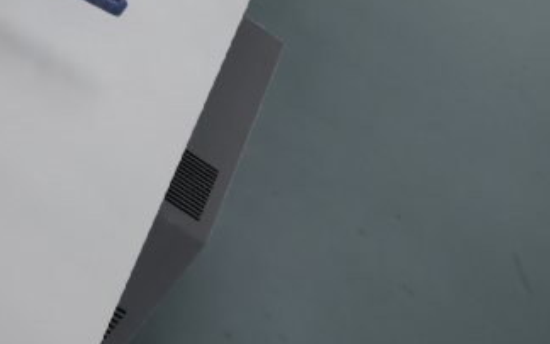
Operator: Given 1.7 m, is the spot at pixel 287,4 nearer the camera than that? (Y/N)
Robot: N
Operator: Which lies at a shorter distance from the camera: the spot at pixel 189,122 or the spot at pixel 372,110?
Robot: the spot at pixel 189,122
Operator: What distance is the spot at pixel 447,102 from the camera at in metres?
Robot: 4.2 m
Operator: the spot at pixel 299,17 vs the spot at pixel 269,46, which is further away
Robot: the spot at pixel 299,17
